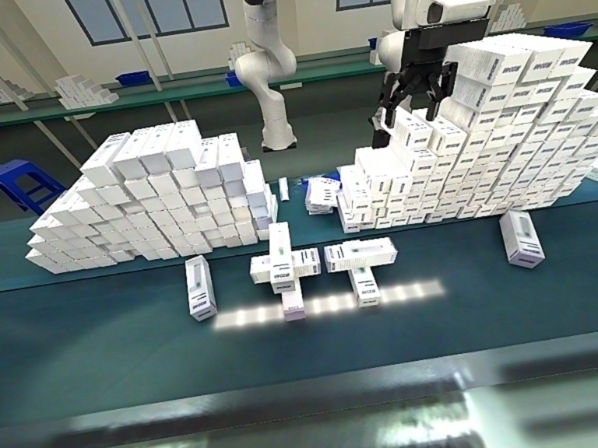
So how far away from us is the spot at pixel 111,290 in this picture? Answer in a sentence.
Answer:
Looking through the camera, the spot at pixel 111,290 is about 64 cm away.
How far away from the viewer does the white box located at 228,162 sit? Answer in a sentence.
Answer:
From the lens, the white box located at 228,162 is about 50 cm away.
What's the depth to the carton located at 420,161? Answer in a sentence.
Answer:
The distance between the lens and the carton located at 420,161 is 51 cm.
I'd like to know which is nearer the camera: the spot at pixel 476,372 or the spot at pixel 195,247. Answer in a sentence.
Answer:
Between the spot at pixel 476,372 and the spot at pixel 195,247, the lens is nearest to the spot at pixel 476,372.
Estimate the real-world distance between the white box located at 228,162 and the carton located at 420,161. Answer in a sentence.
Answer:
Measured in 3D, the distance from the white box located at 228,162 to the carton located at 420,161 is 45 cm.
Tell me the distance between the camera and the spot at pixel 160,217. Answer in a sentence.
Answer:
The spot at pixel 160,217 is at a depth of 56 cm.
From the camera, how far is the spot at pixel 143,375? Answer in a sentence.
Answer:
The scene depth at the spot at pixel 143,375 is 48 cm.
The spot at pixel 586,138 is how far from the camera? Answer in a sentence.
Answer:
In this image, the depth of the spot at pixel 586,138 is roughly 51 cm.
